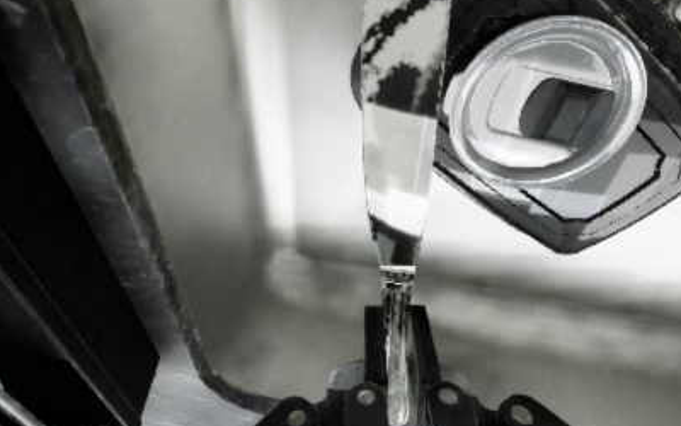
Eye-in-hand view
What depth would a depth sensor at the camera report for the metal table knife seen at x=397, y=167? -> About 10.3 centimetres.
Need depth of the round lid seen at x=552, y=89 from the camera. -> About 17.5 centimetres.
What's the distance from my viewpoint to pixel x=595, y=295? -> About 32.1 centimetres.
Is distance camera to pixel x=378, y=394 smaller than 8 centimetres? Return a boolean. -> False
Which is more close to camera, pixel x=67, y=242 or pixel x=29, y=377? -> Pixel x=67, y=242.
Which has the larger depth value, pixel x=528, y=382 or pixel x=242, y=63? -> Pixel x=528, y=382.
